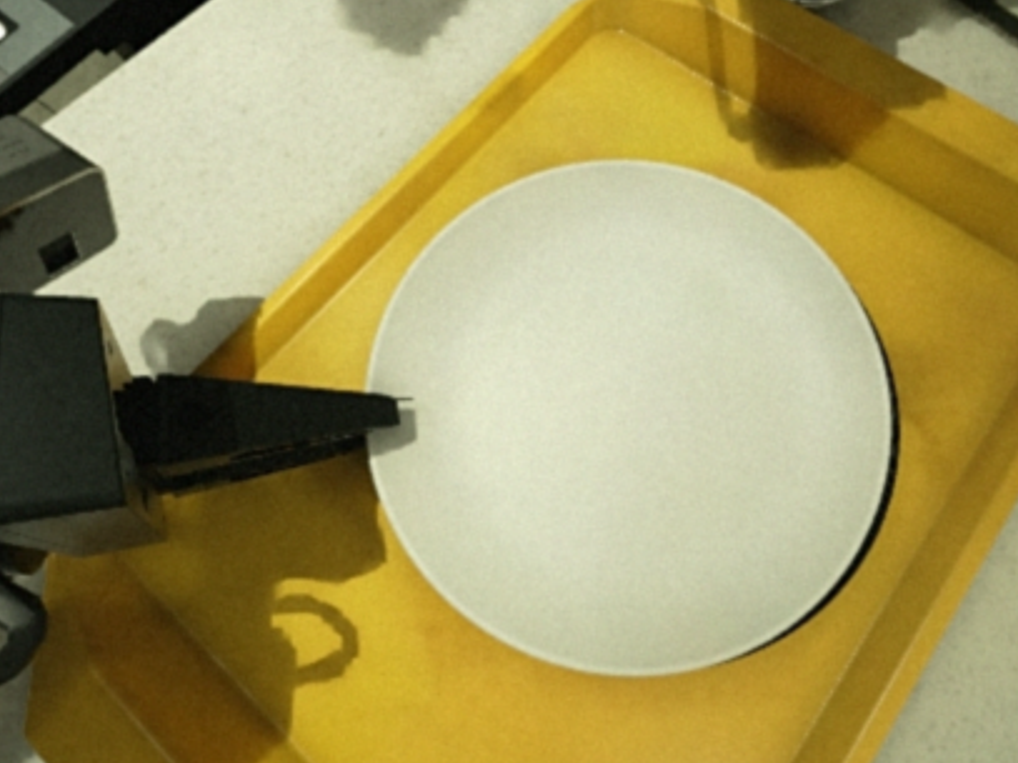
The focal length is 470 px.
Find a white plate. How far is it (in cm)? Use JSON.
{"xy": [539, 481], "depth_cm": 18.6}
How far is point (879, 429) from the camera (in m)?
0.18
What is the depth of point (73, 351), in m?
0.10
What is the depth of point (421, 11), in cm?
27.3
